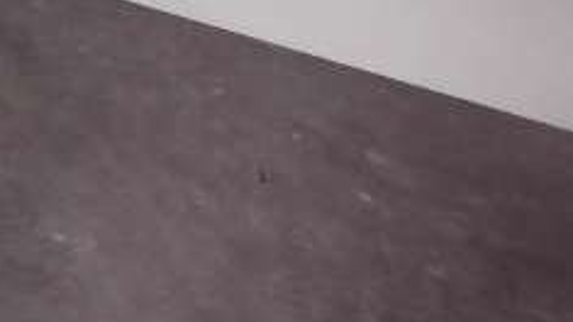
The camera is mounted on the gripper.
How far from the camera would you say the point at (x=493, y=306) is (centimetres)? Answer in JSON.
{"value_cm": 43.9}

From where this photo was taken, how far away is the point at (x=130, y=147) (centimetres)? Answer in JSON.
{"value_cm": 45.1}

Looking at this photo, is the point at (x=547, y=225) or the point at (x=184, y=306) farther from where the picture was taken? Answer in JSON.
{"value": "point at (x=547, y=225)"}

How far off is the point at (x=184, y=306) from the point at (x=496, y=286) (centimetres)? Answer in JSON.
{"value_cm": 21.5}

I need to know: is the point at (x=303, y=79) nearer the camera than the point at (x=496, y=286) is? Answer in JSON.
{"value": false}

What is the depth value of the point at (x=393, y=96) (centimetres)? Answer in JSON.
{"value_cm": 69.4}

